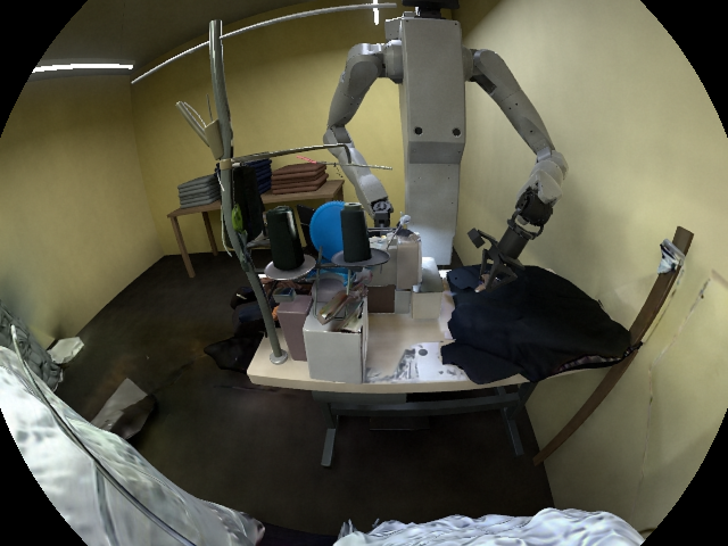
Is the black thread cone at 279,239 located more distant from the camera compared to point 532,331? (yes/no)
No.

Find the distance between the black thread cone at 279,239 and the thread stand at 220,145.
19.6 cm.

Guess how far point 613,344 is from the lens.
47.4 cm.

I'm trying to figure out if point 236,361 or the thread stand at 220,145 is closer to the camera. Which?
The thread stand at 220,145.

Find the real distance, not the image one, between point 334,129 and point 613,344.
126.7 cm.

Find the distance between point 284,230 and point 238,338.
119.5 cm.

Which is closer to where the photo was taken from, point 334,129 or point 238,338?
Point 334,129.

